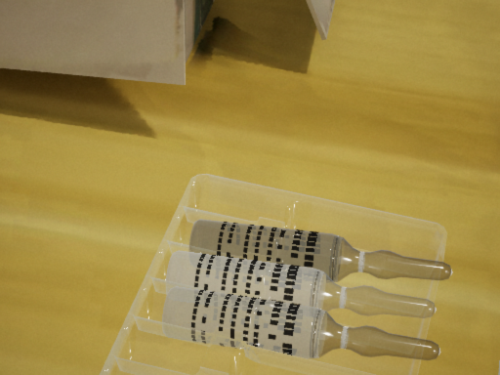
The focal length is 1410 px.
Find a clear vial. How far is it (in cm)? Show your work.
Position in the image: (261, 331)
Endpoints: (166, 299), (430, 360)
Apparent size = sqrt((430 - 166)^2 + (360 - 299)^2) = 271 px
Real size ≈ 9.1 cm
Distance from the camera = focal length * real size / apparent size = 1410 * 9.1 / 271 = 47.3 cm
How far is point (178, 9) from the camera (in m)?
0.548
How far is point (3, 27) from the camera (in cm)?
56.1
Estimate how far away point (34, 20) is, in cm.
55.8
